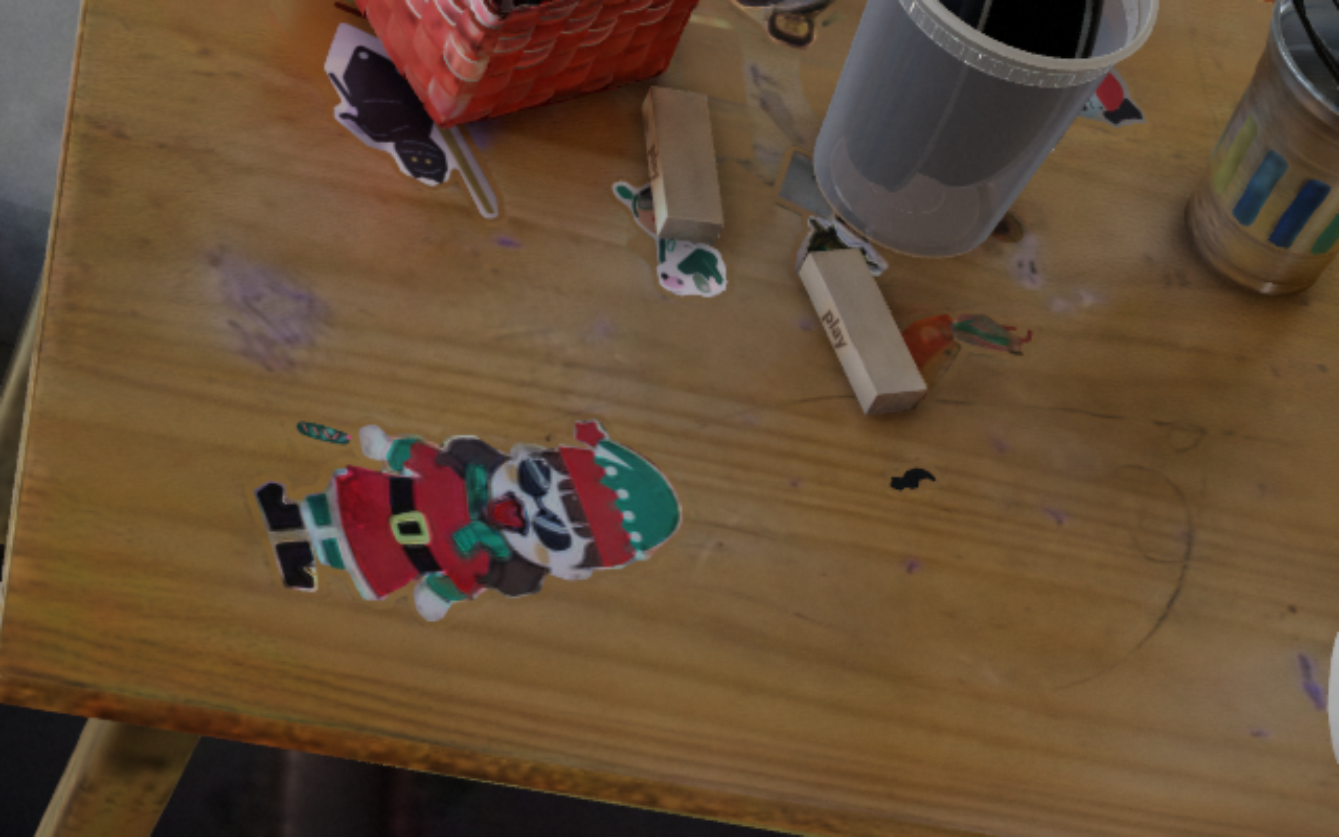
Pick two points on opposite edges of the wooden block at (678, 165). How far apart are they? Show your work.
True span ≈ 2.8 cm
Edge pixels: (648, 169), (715, 161)
Span in the image = √((715 - 648)² + (169 - 161)²) = 67 px
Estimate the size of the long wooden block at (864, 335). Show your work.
True span ≈ 7.8 cm
Edge pixels: (824, 251), (901, 412)
Span in the image = √((901 - 824)² + (412 - 251)²) = 178 px
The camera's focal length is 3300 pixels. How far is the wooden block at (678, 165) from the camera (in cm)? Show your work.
Distance = focal length × true span / span in the image = 3300 × 2.8 / 67 = 137.9 cm
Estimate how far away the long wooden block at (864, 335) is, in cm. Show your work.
Distance = focal length × true span / span in the image = 3300 × 7.8 / 178 = 144.6 cm
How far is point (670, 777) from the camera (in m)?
1.204
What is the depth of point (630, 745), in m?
1.207
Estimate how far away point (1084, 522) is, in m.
1.347
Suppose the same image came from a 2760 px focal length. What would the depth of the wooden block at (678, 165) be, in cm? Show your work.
Distance = focal length × true span / span in the image = 2760 × 2.8 / 67 = 115.3 cm
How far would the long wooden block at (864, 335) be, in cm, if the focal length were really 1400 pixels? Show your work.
Distance = focal length × true span / span in the image = 1400 × 7.8 / 178 = 61.3 cm
